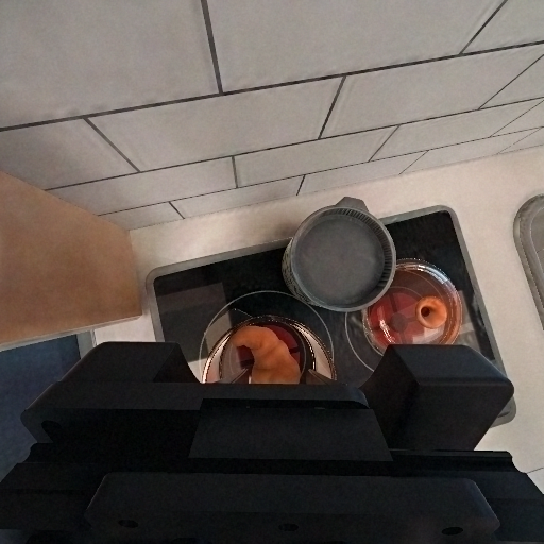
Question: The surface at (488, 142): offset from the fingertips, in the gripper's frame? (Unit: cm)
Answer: 17.3 to the right / 14.7 up / 10.6 forward

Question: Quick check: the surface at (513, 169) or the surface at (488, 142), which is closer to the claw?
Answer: surface at (488, 142)

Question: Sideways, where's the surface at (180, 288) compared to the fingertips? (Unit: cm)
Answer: 7.9 to the left

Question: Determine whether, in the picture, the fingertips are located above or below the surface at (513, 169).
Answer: below

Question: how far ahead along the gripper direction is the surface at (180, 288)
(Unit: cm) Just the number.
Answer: 4.7

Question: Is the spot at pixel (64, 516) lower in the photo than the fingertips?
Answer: yes

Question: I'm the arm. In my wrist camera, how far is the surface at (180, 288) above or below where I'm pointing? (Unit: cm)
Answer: 4.0 up

